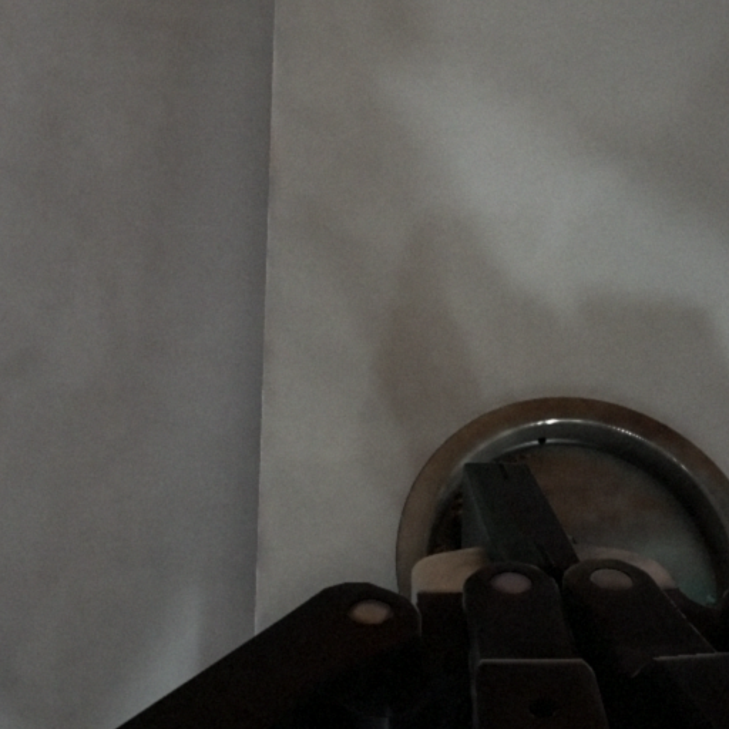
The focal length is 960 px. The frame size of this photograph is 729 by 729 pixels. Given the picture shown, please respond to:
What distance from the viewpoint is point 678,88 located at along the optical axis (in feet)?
0.70

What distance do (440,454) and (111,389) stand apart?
94 millimetres

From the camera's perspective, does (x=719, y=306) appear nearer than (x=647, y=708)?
No

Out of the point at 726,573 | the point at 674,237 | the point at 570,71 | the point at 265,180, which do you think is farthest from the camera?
the point at 265,180

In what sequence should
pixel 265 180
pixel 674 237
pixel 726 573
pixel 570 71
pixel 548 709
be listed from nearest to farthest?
pixel 548 709
pixel 726 573
pixel 674 237
pixel 570 71
pixel 265 180

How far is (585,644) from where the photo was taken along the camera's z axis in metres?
0.12

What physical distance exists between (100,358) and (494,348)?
10.2 cm

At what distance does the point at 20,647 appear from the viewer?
0.20 m

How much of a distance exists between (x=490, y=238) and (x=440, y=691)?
0.10 meters

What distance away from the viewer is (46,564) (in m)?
0.21

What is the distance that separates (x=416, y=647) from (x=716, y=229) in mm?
122

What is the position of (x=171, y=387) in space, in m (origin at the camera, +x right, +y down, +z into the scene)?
(-0.046, 0.006, 0.229)

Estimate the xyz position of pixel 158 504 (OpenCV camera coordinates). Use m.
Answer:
(-0.046, 0.032, 0.215)

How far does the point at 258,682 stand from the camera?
0.10m

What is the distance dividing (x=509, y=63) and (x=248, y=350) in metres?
0.09

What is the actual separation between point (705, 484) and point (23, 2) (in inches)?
9.73

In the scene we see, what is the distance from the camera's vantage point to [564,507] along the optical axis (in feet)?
0.58

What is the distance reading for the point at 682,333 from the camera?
0.18 m

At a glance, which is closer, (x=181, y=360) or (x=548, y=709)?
(x=548, y=709)

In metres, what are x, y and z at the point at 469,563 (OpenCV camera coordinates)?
(0.015, 0.028, 0.138)

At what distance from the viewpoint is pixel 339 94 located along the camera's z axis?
21.6cm

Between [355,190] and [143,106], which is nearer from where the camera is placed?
[355,190]

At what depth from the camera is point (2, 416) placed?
22.6cm
